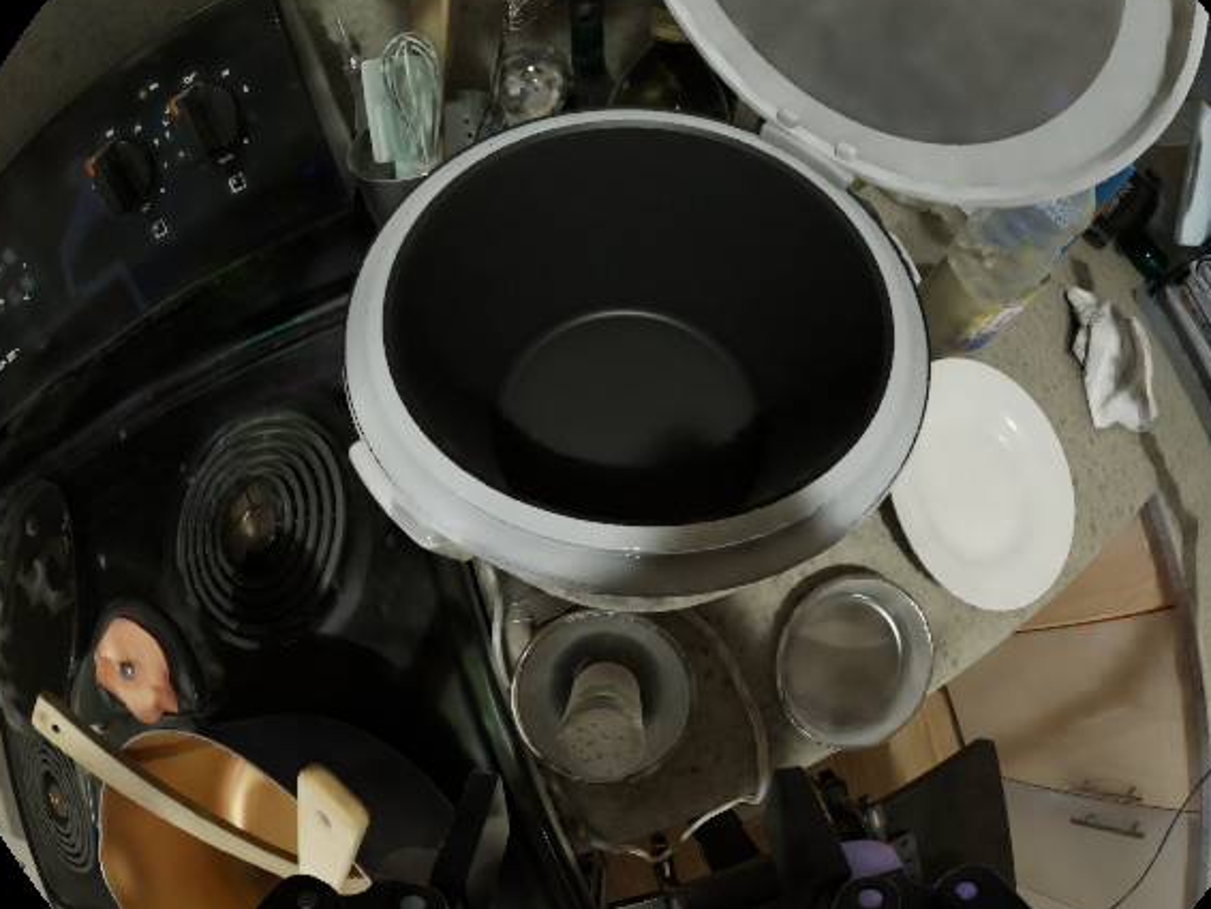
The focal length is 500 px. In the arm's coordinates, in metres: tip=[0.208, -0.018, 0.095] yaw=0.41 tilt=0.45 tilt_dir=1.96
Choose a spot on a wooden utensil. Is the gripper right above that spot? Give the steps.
Wooden utensil: at (272, 860)
Where the gripper would land: (625, 712)
Offset right in the picture ≈ -0.198 m
Offset up in the picture ≈ -0.115 m
Picture right, in the arm's axes = (cos(yaw), sin(yaw)) = (cos(0.41), sin(0.41)) = (0.917, 0.399)
Picture up, in the arm's axes = (-sin(yaw), cos(yaw)) = (-0.399, 0.917)
Move = offset right · picture right + offset up · picture up = -0.198 · (0.917, 0.399) + (-0.115) · (-0.399, 0.917) = (-0.136, -0.184) m
Target = tip + move = (0.208, -0.018) + (-0.136, -0.184) = (0.072, -0.202) m
Length of the move = √((-0.136)² + (-0.184)²) = 0.229 m
Lined up (within 0.02 m)? 0.229 ≥ 0.02, so no
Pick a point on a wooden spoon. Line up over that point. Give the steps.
Wooden spoon: at (437, 11)
Where the gripper would land: (625, 712)
Offset right in the picture ≈ -0.126 m
Offset up in the picture ≈ 0.386 m
Picture right, in the arm's axes = (cos(yaw), sin(yaw)) = (cos(0.41), sin(0.41)) = (0.917, 0.399)
Picture up, in the arm's axes = (-sin(yaw), cos(yaw)) = (-0.399, 0.917)
Move = offset right · picture right + offset up · picture up = -0.126 · (0.917, 0.399) + 0.386 · (-0.399, 0.917) = (-0.270, 0.304) m
Target = tip + move = (0.208, -0.018) + (-0.270, 0.304) = (-0.062, 0.286) m
Length of the move = √((-0.270)² + 0.304²) = 0.407 m
Already lined up (within 0.02 m)? 0.407 ≥ 0.02, so no
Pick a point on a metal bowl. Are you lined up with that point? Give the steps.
Metal bowl: at (835, 634)
Where the gripper would land: (625, 712)
Offset right in the picture ≈ 0.162 m
Offset up in the picture ≈ 0.034 m
Picture right, in the arm's axes = (cos(yaw), sin(yaw)) = (cos(0.41), sin(0.41)) = (0.917, 0.399)
Picture up, in the arm's axes = (-sin(yaw), cos(yaw)) = (-0.399, 0.917)
Move = offset right · picture right + offset up · picture up = 0.162 · (0.917, 0.399) + 0.034 · (-0.399, 0.917) = (0.135, 0.096) m
Target = tip + move = (0.208, -0.018) + (0.135, 0.096) = (0.343, 0.078) m
Length of the move = √(0.135² + 0.096²) = 0.166 m
Lined up (within 0.02 m)? 0.166 ≥ 0.02, so no
